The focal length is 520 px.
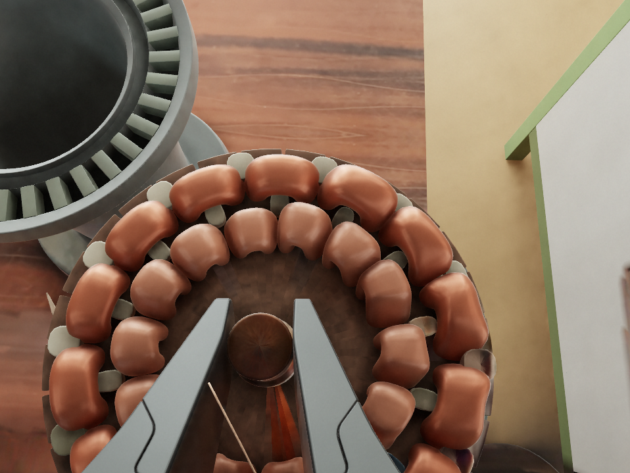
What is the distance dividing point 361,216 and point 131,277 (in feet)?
0.23

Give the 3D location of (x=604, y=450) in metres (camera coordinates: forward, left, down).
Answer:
(0.797, -0.437, 0.323)

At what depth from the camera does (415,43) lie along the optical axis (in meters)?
0.43

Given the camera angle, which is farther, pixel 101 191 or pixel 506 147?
pixel 506 147

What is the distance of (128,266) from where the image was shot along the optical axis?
15.2 cm

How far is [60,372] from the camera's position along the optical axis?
13.8 centimetres

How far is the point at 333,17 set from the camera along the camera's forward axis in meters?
0.44

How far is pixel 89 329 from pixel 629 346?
0.79 meters

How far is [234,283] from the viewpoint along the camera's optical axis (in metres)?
0.15

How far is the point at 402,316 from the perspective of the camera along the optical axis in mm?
149

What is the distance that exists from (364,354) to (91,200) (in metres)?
0.13

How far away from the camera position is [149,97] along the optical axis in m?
0.22

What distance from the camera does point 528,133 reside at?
109.5cm

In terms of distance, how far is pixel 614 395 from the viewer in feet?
2.54

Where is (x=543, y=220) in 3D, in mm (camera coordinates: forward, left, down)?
(1019, -442, -31)

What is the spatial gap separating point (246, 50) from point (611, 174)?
0.62 meters

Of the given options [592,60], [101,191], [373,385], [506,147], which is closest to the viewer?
[373,385]

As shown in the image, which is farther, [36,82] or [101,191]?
[36,82]

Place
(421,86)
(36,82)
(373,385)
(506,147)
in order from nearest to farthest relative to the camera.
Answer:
(373,385), (36,82), (421,86), (506,147)

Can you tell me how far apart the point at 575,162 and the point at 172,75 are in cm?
84.2

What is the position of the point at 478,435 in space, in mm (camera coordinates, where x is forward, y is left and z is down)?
(137, -42, 51)

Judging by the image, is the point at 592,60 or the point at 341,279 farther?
the point at 592,60

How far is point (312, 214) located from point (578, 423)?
907mm
